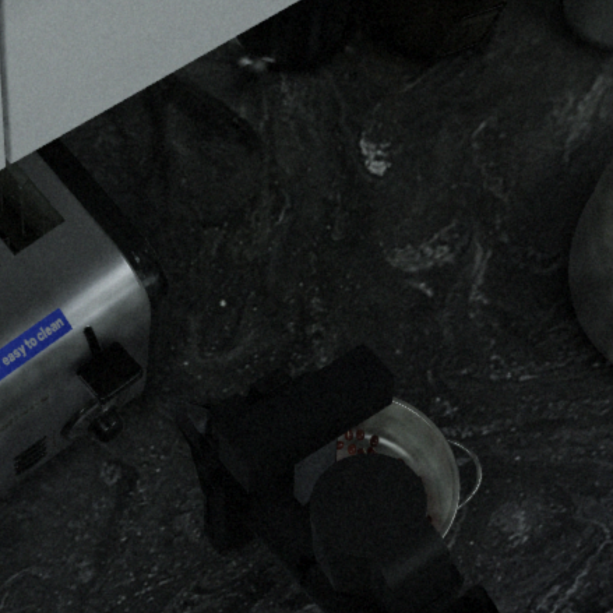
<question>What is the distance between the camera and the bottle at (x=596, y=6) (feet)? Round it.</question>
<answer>6 ft.</answer>
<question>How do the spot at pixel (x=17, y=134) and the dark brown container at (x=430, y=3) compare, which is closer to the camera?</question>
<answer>The spot at pixel (x=17, y=134).</answer>
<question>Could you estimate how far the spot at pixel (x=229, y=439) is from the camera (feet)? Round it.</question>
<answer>4 ft.</answer>
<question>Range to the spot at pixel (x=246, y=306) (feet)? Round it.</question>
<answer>5 ft.</answer>
